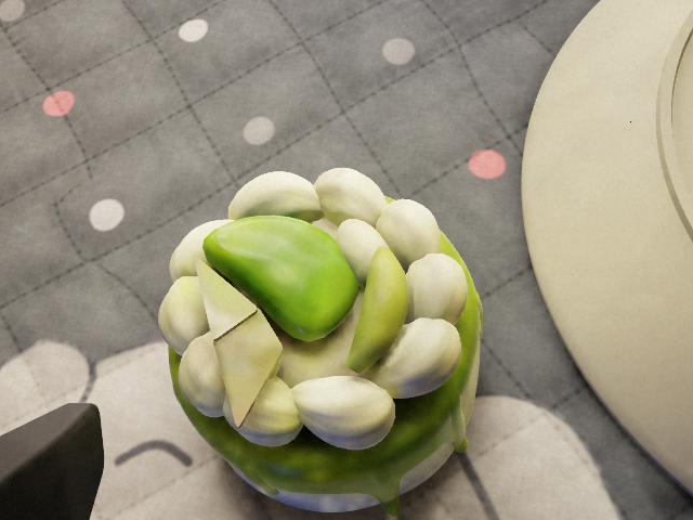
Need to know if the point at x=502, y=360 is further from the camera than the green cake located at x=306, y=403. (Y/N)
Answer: Y
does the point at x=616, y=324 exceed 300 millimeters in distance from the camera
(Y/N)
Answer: N
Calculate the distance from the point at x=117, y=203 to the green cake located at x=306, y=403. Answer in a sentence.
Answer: Going straight from the point at x=117, y=203 to the green cake located at x=306, y=403 covers 10.8 centimeters.
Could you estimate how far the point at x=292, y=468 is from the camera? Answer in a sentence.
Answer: The point at x=292, y=468 lies at roughly 14.8 centimeters from the camera.
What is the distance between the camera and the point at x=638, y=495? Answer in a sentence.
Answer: Looking through the camera, the point at x=638, y=495 is about 17.5 centimeters away.
